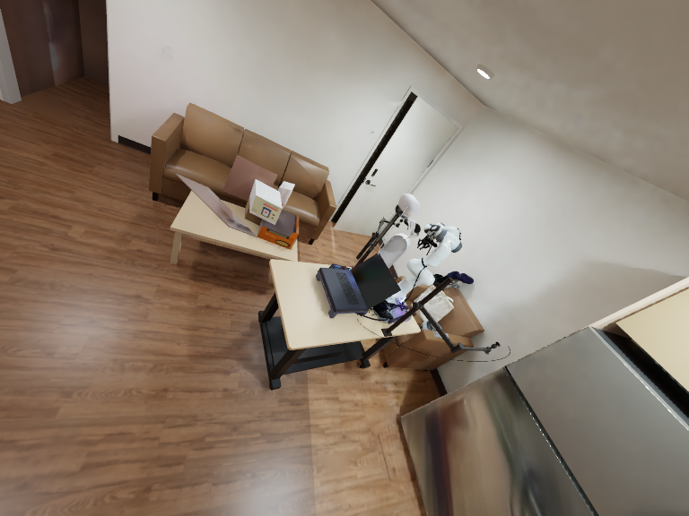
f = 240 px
Q: Any idea how far the surface at 356,274 is from the laptop seen at 343,288?
A: about 0.20 meters
Q: Does the surface at 437,35 fall at a range of less than 4.1 meters from the camera? Write 1 for yes and 0 for no.
A: 1
Q: Can you tell how far the laptop seen at 343,288 is from the camera?
A: about 1.75 meters
Q: Between the surface at 467,38 and the surface at 652,123, which is at greater depth?
A: the surface at 467,38
Q: please estimate depth for the surface at 521,85
A: about 1.74 meters
